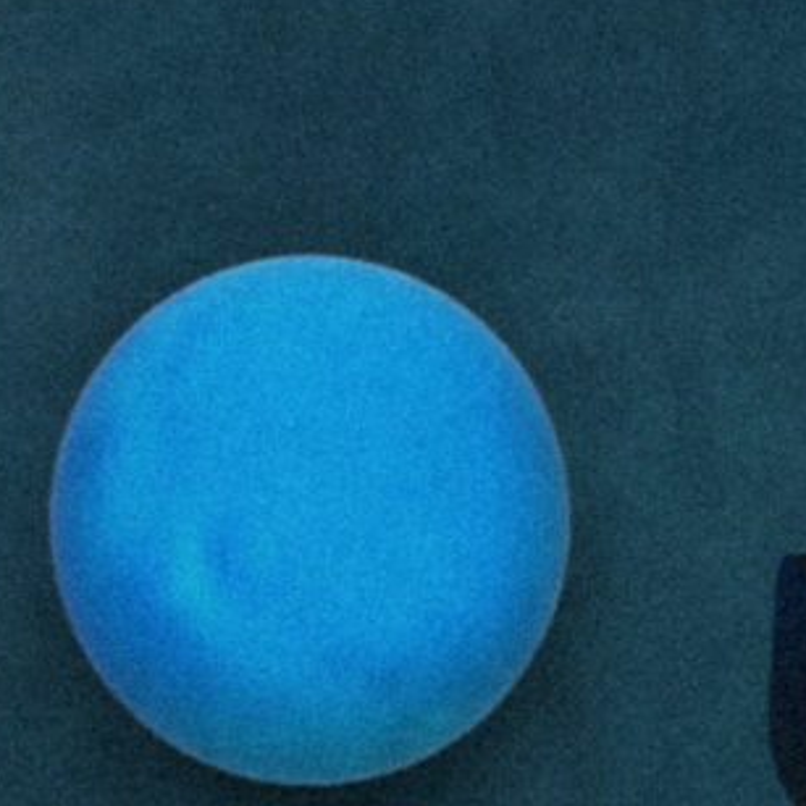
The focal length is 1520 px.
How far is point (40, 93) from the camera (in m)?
0.241
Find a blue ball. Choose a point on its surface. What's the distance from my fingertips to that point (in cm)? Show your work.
Where the fingertips would meet: at (320, 619), depth ≈ 14.9 cm
Blue ball: at (255, 494), depth ≈ 15.8 cm
Ahead = object depth - fingertip depth = 15.8 - 14.9 = 0.9 cm
Right of the fingertips ≈ -0.7 cm
Down from the fingertips ≈ -1.1 cm
Distance = sqrt(ahead^2 + right^2 + down^2) = sqrt(0.9^2 + (-0.7)^2 + (-1.1)^2) = 1.6 cm
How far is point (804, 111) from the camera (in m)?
0.241
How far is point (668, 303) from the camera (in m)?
0.230
